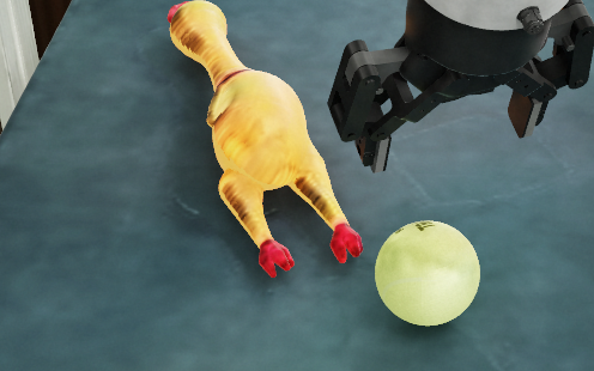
In camera coordinates, the yellow tennis ball at [440, 280] has a depth of 36.4 in.
The range from the camera to point [480, 16] is 28.3 in.
The yellow rubber chicken at [273, 127] and point [408, 237] sit about 6.3 in from each other.
Seen from the camera, the yellow rubber chicken at [273, 127] lies at a depth of 41.3 in.
